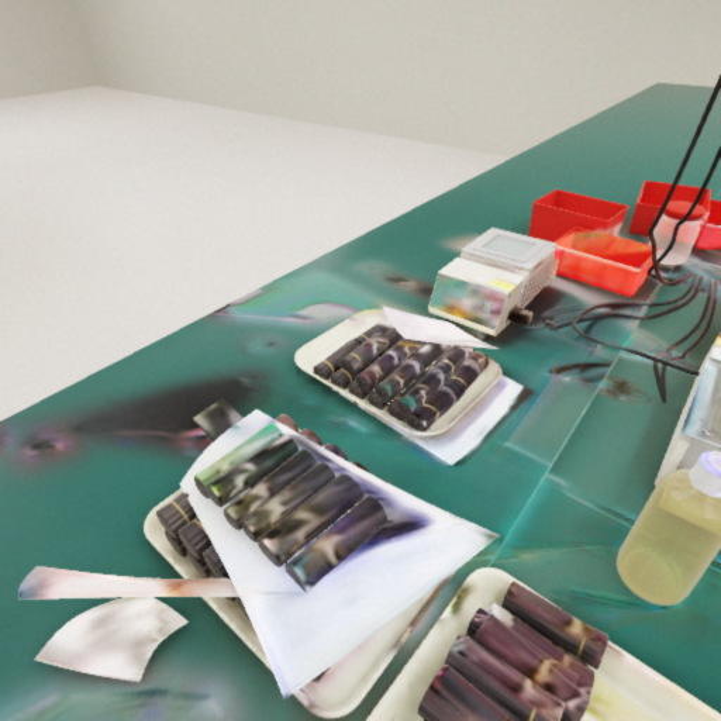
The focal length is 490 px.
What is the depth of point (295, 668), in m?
0.38
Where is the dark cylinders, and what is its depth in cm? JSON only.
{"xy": [330, 499], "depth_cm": 48.8}
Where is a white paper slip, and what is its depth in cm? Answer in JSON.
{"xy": [120, 642], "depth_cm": 46.4}
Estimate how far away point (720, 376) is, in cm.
64.1
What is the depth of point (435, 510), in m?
0.51
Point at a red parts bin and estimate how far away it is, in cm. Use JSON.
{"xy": [607, 269], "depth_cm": 98.9}
